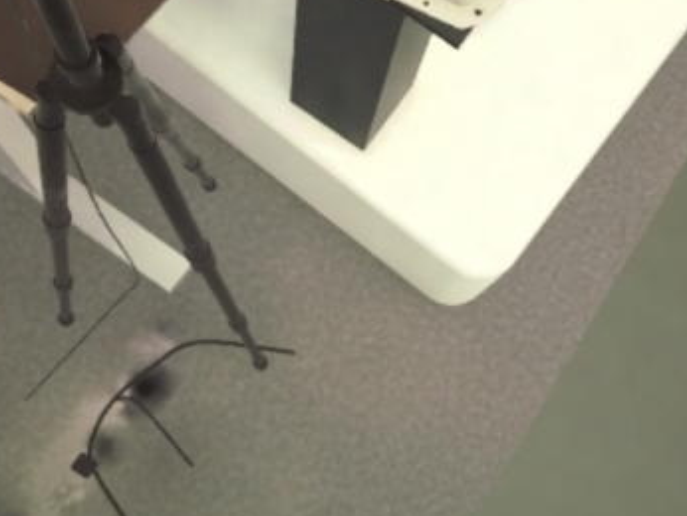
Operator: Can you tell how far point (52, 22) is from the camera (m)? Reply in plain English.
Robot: Its depth is about 0.705 m.
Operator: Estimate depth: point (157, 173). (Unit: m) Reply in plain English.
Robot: I'd estimate 0.937 m.
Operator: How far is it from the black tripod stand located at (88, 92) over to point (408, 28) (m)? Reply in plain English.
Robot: Looks like 0.448 m.
